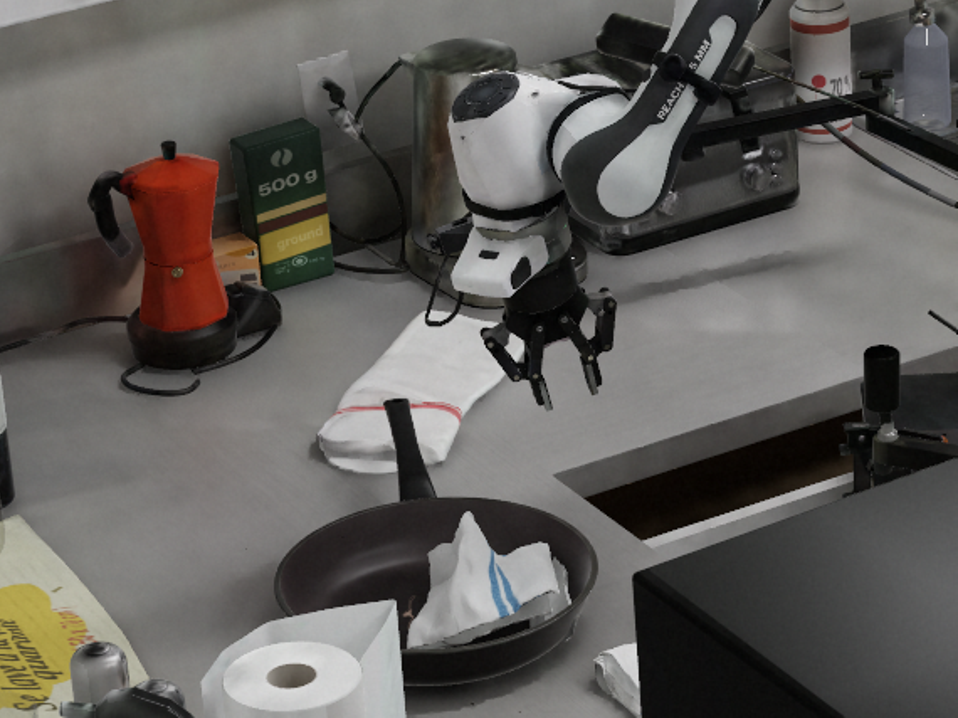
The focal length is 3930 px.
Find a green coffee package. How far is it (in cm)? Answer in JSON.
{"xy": [291, 158], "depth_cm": 450.2}
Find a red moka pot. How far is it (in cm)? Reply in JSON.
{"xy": [194, 274], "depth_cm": 434.5}
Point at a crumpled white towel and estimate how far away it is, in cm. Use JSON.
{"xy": [469, 565], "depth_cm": 374.8}
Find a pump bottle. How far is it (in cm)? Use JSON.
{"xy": [822, 31], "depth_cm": 477.8}
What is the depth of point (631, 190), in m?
3.596
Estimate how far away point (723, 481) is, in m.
4.487
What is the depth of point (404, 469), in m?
3.964
